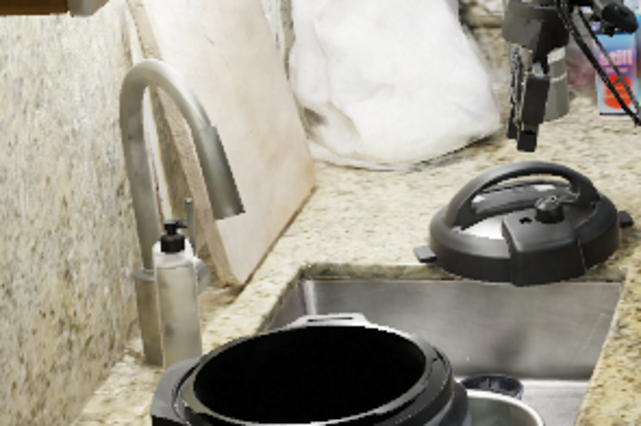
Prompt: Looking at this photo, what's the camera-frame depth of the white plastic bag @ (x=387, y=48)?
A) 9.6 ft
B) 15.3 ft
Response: A

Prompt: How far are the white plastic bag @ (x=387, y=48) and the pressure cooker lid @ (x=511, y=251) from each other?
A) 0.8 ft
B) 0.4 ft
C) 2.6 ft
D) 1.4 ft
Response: D

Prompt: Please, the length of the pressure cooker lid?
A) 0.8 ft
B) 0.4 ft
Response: A

